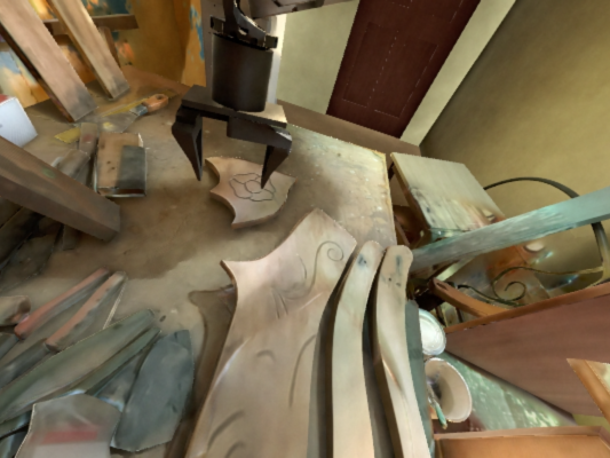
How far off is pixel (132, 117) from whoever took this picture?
51.4 cm

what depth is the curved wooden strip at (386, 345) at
30.5 cm

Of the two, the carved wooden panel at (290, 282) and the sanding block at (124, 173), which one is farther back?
the sanding block

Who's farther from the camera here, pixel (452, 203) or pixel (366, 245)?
pixel (452, 203)

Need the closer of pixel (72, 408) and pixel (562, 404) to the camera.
pixel (72, 408)

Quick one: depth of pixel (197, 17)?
110.5 cm

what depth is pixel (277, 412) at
23.0 cm

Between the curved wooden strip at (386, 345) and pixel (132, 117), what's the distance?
66.0 cm

